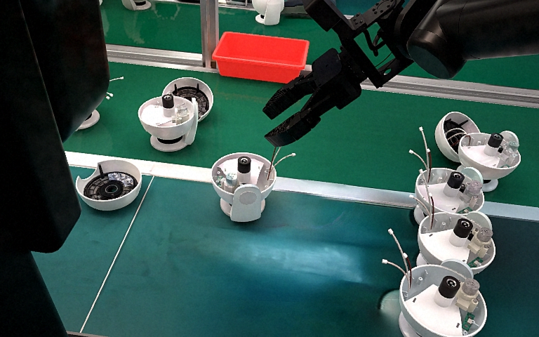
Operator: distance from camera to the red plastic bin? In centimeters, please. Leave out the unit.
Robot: 134
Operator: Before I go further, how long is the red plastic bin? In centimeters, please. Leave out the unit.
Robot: 25
